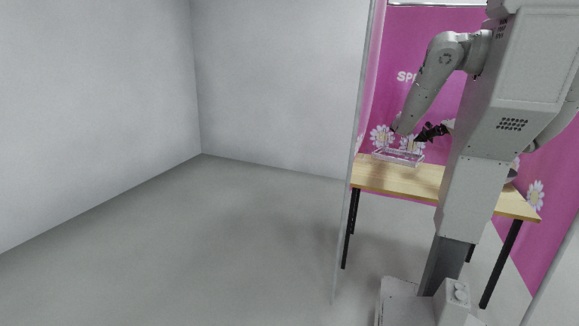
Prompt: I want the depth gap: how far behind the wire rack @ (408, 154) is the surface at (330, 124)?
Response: 127 cm

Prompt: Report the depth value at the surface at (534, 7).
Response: 76 cm

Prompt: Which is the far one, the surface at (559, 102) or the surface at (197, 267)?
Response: The surface at (197, 267)

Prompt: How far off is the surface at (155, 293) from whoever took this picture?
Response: 180 cm

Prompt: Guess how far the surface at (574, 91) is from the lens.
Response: 97 cm

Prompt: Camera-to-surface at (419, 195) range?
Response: 164 cm

